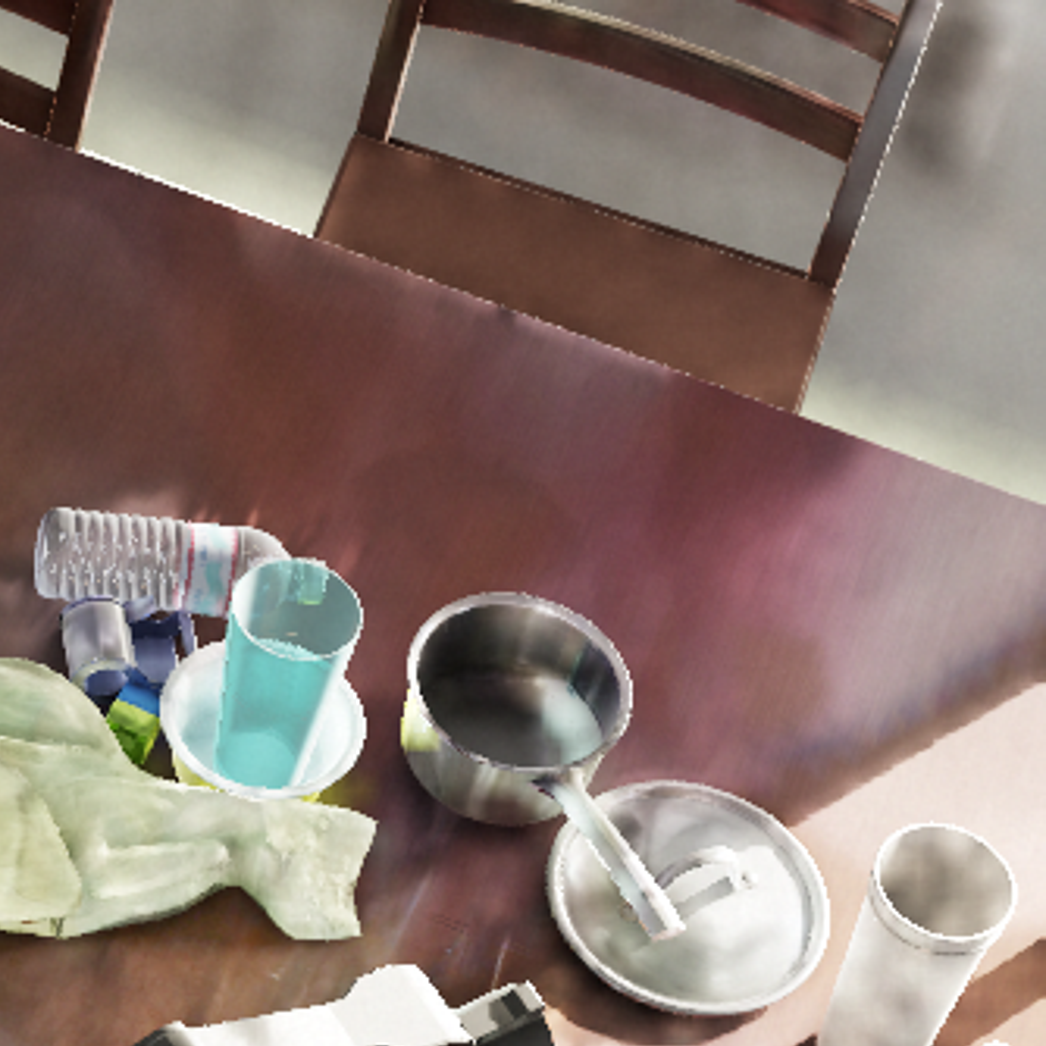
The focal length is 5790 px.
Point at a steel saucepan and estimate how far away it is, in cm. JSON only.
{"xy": [530, 737], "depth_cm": 395.7}
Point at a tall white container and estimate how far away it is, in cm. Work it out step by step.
Position in the image: (903, 953)
Endpoints: (851, 942), (967, 980)
Size in pixels = sqrt((967 - 851)**2 + (980 - 942)**2) = 122 px
Physical size ~ 7.8 cm
Distance = focal length * physical size / size in pixels = 5790 * 7.8 / 122 = 370.2 cm
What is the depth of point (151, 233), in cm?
418.0
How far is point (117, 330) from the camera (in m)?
4.121
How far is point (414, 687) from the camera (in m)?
3.868
